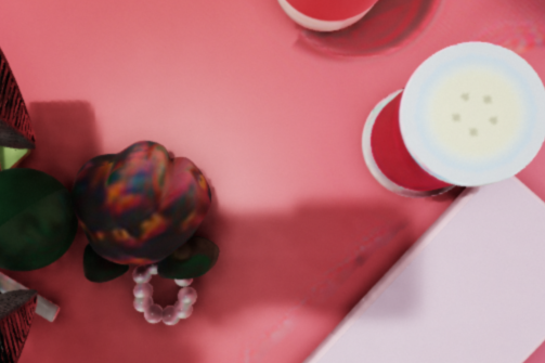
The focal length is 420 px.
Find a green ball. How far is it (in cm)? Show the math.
Position in the image: (23, 210)
Endpoints: (20, 167), (20, 270)
Apparent span = 270 - 167 = 103 px
True span ≈ 4.3 cm
Distance = focal length * true span / apparent span = 420 * 4.3 / 103 = 17.5 cm
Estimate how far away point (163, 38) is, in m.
0.200
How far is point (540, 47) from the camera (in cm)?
19.2
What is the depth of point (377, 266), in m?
0.196
